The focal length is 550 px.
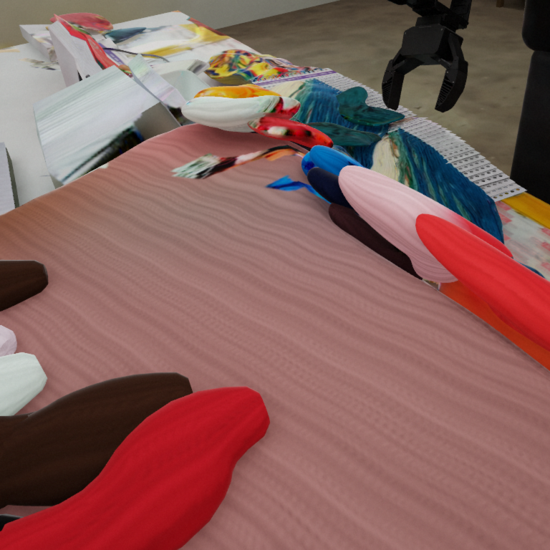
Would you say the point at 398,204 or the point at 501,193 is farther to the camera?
the point at 501,193

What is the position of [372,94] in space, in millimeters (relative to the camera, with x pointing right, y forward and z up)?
(246, 1404, 459)

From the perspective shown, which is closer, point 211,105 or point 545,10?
point 211,105

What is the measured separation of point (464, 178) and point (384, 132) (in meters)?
0.238

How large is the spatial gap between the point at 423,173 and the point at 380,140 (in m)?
0.157

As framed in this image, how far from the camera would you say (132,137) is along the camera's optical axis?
3.395 feet

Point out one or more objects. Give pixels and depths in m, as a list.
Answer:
- white yarn skein (208,109): 0.825 m
- bright blue yarn skein (319,157): 0.709 m
- coral-red yarn skein (511,288): 0.489 m

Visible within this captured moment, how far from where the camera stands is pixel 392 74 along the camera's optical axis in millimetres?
947

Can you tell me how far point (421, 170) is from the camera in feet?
3.586

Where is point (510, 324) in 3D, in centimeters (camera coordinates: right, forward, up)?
(23.0, 54.2, -4.8)

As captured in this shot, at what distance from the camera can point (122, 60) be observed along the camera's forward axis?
1962 mm

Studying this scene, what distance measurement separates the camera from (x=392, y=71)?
95.0 cm

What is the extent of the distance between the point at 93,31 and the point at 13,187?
4.827ft

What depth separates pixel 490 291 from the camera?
1.637 ft

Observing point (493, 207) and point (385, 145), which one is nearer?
point (493, 207)

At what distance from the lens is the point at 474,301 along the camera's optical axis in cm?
62.3

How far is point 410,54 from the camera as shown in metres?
0.906

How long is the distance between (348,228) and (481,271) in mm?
190
